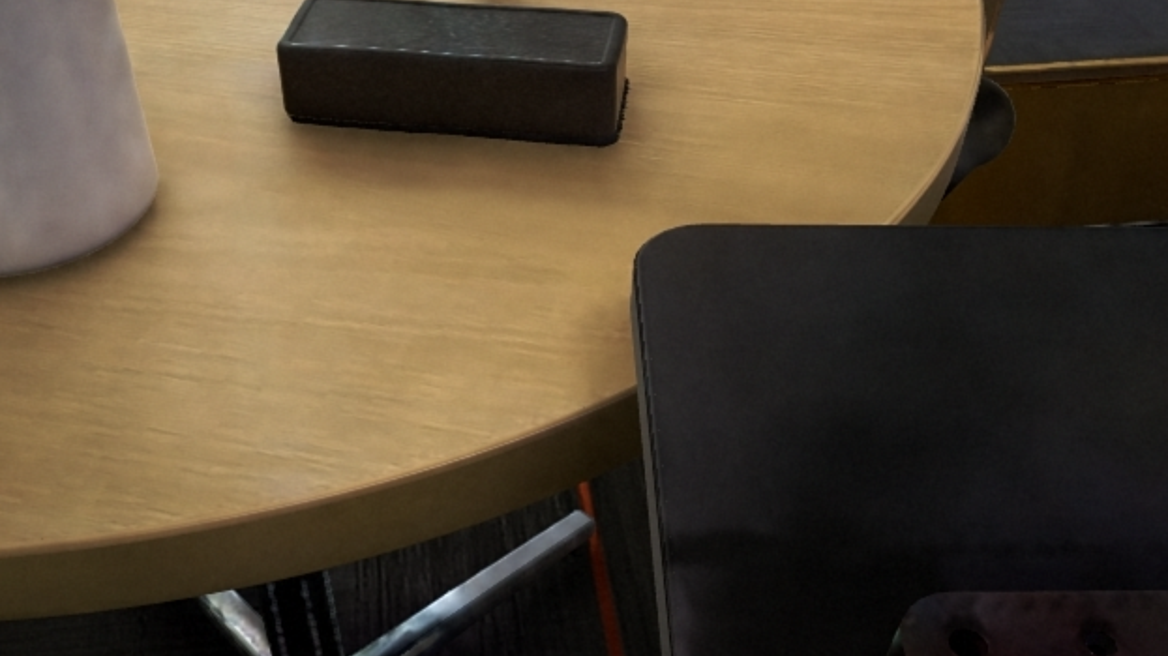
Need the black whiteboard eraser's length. 128 millimeters
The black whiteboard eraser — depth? 428 millimeters
